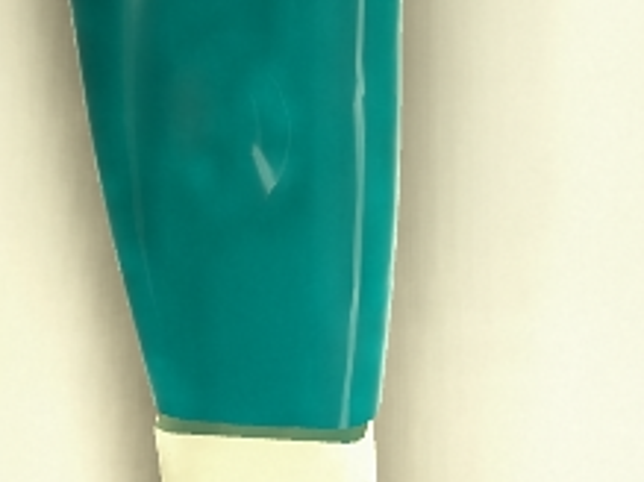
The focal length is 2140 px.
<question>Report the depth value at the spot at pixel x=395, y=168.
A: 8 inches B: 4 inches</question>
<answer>B: 4 inches</answer>
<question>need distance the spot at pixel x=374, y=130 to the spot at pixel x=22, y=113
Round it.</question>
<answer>1 inch.</answer>
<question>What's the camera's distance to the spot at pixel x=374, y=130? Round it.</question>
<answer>4 inches.</answer>
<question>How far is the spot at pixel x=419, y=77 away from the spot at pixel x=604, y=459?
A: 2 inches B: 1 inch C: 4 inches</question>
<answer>B: 1 inch</answer>
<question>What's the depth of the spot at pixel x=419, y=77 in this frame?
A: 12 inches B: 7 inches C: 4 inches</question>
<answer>C: 4 inches</answer>
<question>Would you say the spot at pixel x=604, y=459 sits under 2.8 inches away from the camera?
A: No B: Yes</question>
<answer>A: No</answer>
